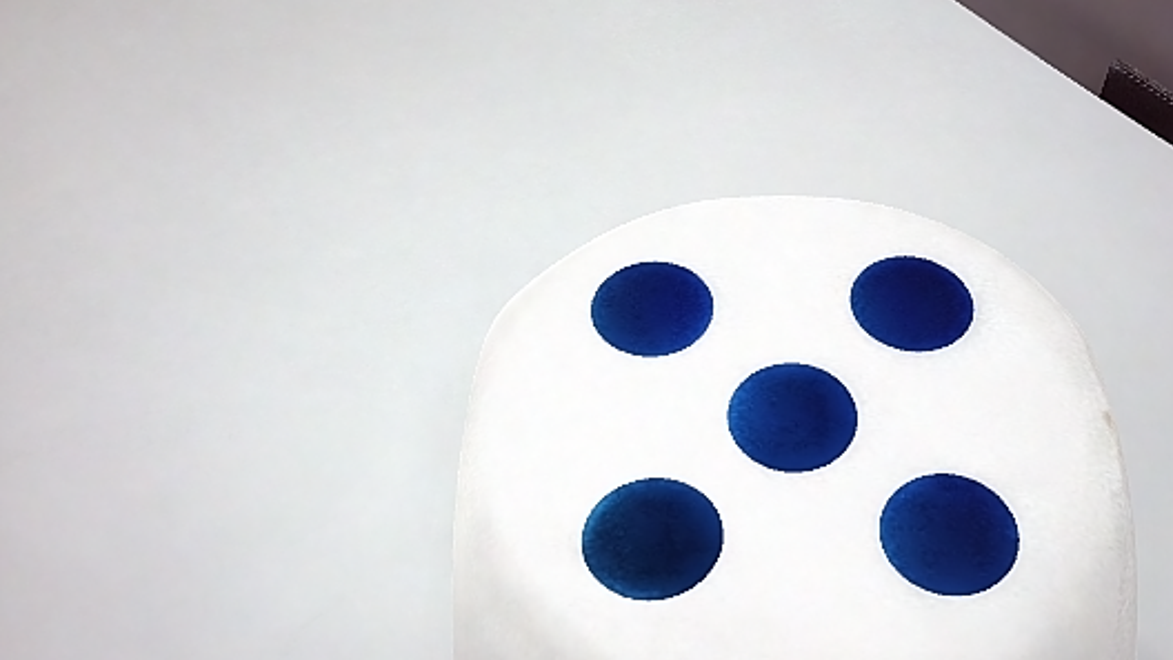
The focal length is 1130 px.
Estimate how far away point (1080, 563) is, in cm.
12.6
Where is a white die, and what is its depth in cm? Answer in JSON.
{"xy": [732, 618], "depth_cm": 12.2}
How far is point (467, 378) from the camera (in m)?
0.242
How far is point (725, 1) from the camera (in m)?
0.307
